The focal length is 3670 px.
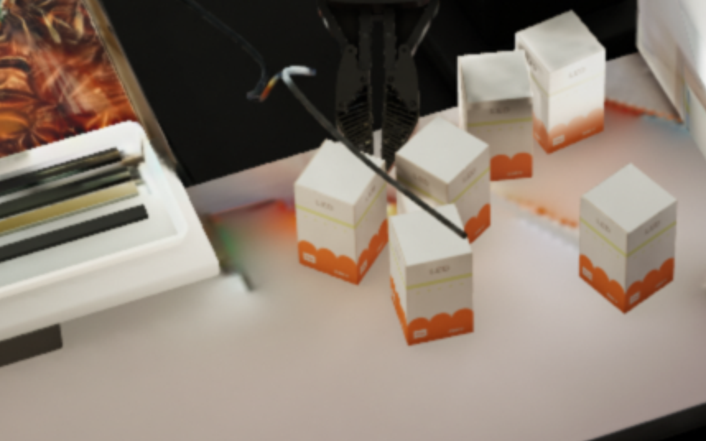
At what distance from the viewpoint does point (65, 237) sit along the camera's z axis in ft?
8.666

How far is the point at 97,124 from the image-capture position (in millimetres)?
2726

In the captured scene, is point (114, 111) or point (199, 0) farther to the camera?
point (199, 0)

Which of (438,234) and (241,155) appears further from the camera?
(241,155)

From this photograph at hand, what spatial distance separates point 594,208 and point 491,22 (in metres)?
0.783

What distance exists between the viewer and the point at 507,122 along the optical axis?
2.684m

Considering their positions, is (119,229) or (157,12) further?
(157,12)

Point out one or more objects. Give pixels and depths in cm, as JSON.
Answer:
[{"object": "long black cord", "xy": [303, 101], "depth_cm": 264.0}, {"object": "black strip", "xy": [114, 180], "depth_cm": 267.7}, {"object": "orange white bulb box", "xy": [568, 73], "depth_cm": 269.3}]

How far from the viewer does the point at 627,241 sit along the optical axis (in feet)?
8.468

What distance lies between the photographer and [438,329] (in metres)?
2.621

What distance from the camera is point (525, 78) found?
268.0 centimetres

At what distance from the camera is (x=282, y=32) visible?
11.299 ft

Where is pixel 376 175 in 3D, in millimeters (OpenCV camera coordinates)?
(16, -32, 2622)

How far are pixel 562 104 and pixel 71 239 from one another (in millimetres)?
378

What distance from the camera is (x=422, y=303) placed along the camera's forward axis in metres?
2.596

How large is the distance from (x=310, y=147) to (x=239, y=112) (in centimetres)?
8.0

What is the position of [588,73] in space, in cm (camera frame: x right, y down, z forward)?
(17.3, -10.9, 270.4)

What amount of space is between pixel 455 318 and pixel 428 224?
76mm
